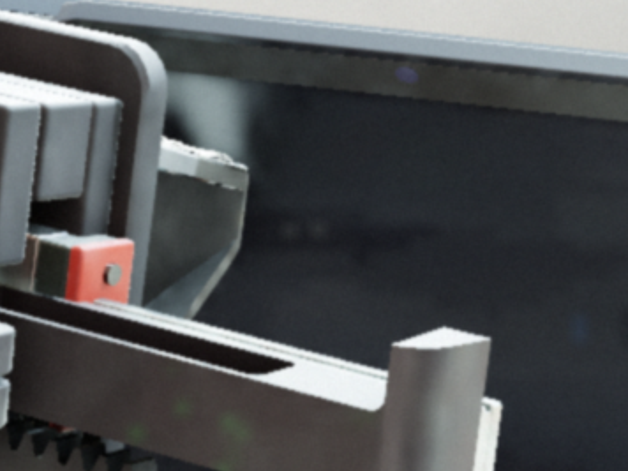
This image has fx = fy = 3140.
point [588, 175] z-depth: 39.7 cm
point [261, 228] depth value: 42.6 cm
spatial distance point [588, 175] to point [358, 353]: 5.9 cm
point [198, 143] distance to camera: 41.5 cm
